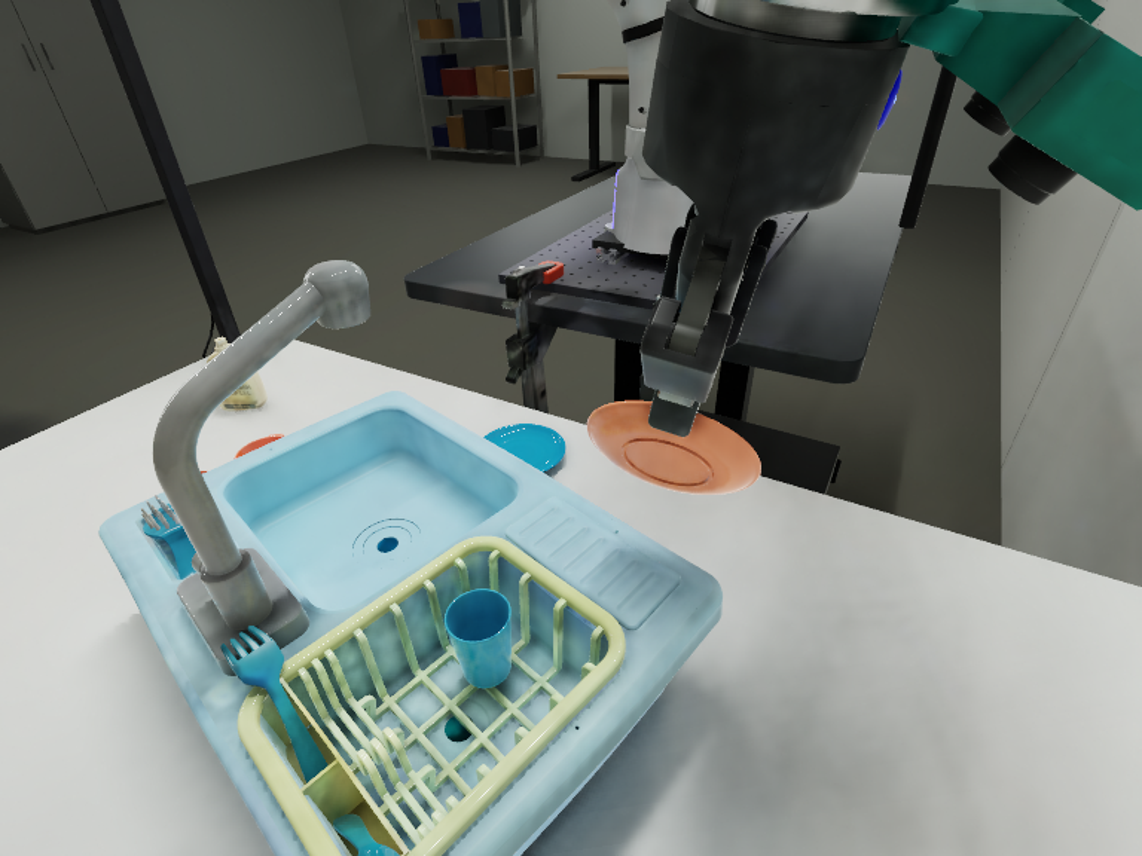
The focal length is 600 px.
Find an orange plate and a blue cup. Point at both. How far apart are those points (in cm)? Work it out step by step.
Orange plate: pixel (675, 467), depth ~ 33.7 cm
Blue cup: pixel (485, 645), depth ~ 35.3 cm
Offset in the image plane ~ 15.2 cm
Depth offset = 35.3 - 33.7 = 1.6 cm
Distance = sqrt(offset in the image plane**2 + depth offset**2) = sqrt(15.2**2 + 1.6**2) = 15.3 cm
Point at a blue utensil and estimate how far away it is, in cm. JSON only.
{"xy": [368, 844], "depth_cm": 26.2}
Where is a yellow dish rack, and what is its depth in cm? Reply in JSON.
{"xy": [336, 777], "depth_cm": 29.5}
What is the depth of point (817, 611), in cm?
47.9
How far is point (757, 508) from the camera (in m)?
0.581
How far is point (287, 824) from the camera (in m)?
0.273
